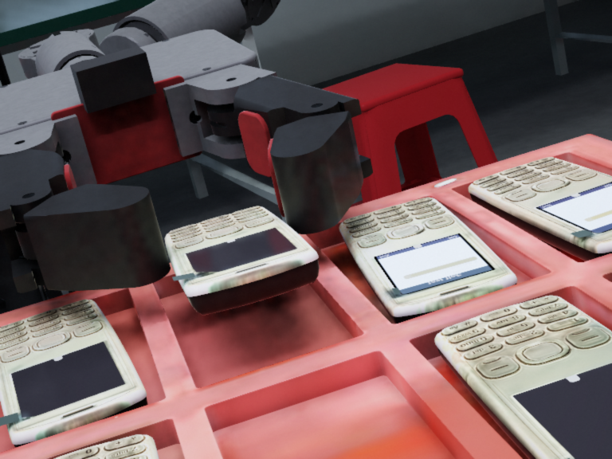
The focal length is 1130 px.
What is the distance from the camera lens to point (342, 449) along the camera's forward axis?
15.12 inches

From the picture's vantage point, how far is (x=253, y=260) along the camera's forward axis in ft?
1.469

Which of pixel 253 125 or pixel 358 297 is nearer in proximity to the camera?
pixel 358 297

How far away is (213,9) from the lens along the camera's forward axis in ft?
3.273

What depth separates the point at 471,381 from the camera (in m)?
0.383

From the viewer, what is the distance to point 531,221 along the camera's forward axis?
0.517 metres

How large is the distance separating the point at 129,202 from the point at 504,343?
0.178m

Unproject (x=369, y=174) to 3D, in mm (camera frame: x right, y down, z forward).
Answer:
(32, -28, 568)

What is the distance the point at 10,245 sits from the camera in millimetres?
537

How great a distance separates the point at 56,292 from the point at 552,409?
971 mm

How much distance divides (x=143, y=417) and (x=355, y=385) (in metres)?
0.080

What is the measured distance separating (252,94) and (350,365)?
0.216m

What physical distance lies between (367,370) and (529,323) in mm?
63

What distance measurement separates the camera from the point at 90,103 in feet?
2.053

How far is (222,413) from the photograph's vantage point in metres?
0.418

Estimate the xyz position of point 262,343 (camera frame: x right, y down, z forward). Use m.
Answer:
(-0.019, 0.049, 0.486)

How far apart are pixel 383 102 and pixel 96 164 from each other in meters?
1.841

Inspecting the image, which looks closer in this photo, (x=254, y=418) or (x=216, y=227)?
(x=254, y=418)

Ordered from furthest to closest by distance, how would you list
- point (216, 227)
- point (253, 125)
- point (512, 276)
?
1. point (253, 125)
2. point (216, 227)
3. point (512, 276)

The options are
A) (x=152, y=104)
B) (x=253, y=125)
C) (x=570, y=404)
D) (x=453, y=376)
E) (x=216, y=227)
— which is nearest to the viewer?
(x=570, y=404)

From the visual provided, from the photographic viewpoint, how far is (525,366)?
0.380 meters

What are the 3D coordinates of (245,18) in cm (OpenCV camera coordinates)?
(-5.5, -19.2, 103.0)
